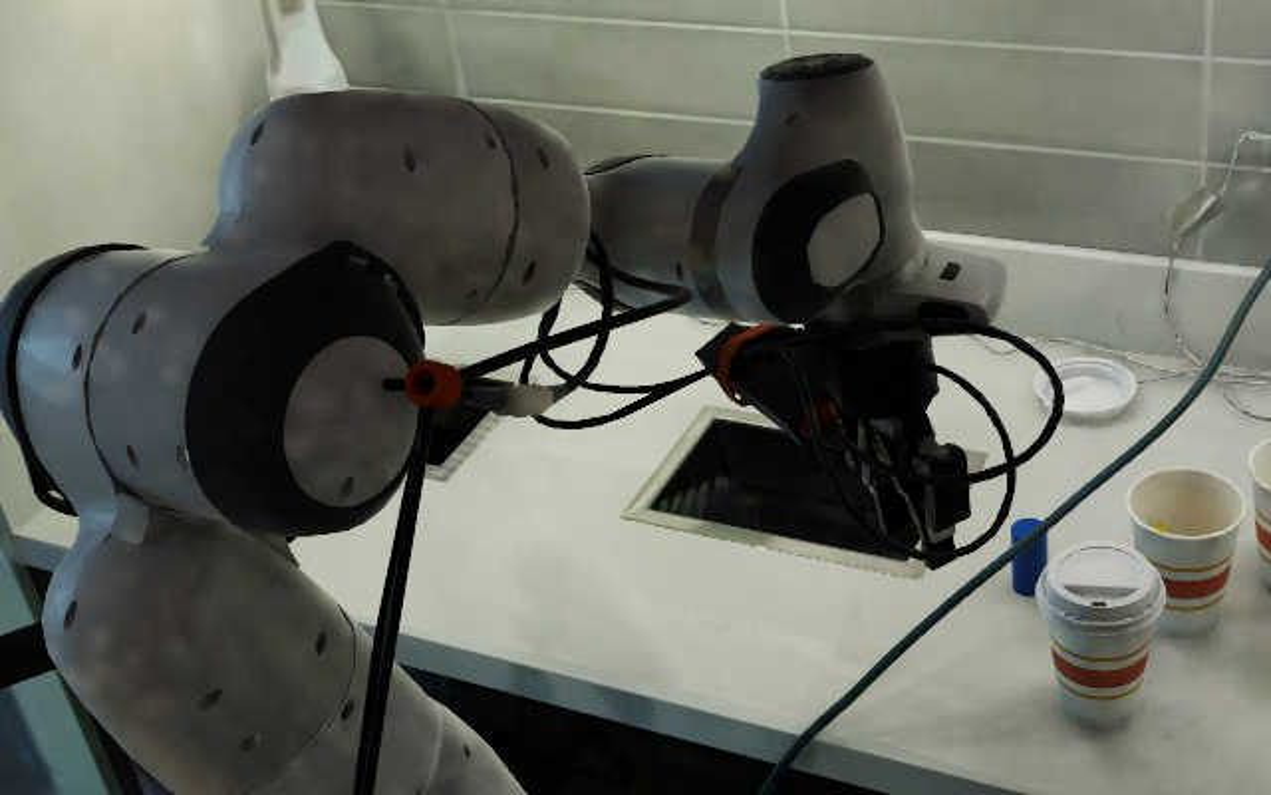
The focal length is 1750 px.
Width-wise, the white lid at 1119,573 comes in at 0.09 metres.
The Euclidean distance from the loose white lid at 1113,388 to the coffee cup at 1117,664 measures 0.46 metres.
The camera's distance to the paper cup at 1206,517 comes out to 1.39 metres.
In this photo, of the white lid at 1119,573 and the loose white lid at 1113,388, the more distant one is the loose white lid.
